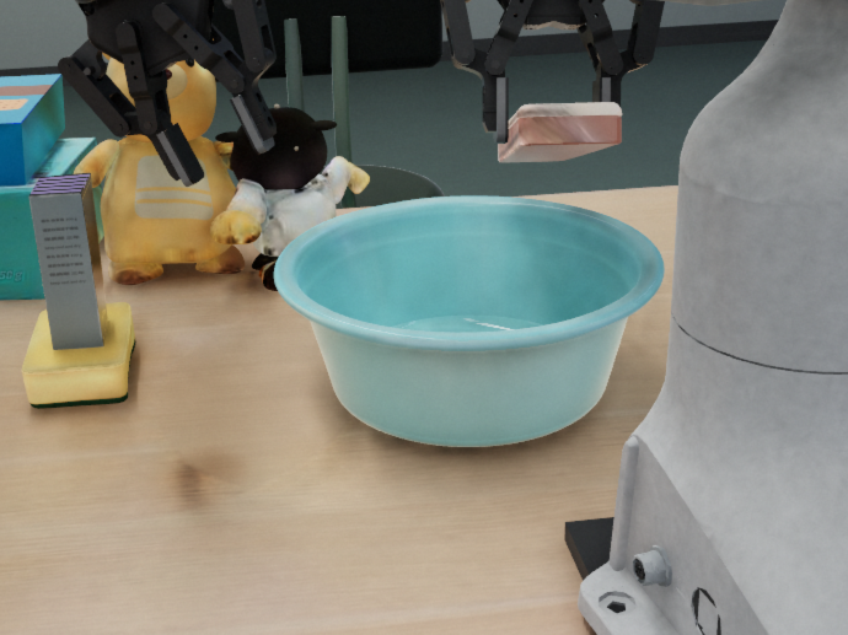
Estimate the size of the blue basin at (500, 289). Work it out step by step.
Physical span: about 17.5 cm
Edges: (309, 321), (626, 321)
Span in the image = 626 - 309 = 317 px
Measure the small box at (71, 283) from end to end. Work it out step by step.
Physical span: about 11.2 cm
Edges: (58, 175), (79, 348)
Span in the image = sqrt((79 - 58)^2 + (348 - 175)^2) = 174 px
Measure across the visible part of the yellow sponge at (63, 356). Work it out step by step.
Physical span: about 7.3 cm
Edges: (24, 360), (132, 351)
Span in the image = sqrt((132 - 24)^2 + (360 - 351)^2) = 108 px
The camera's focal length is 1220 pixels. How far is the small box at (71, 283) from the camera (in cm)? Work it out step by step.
Distance from the camera = focal length * physical span / span in the image = 1220 * 11.2 / 174 = 78.5 cm
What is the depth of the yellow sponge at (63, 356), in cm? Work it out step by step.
Distance from the camera = focal length * physical span / span in the image = 1220 * 7.3 / 108 = 82.5 cm
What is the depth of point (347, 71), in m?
1.416
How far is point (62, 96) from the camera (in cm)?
106.2
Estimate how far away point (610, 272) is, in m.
0.790
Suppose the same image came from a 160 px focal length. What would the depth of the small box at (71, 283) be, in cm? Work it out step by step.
Distance from the camera = focal length * physical span / span in the image = 160 * 11.2 / 174 = 10.3 cm
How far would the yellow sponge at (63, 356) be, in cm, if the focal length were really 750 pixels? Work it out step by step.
Distance from the camera = focal length * physical span / span in the image = 750 * 7.3 / 108 = 50.7 cm
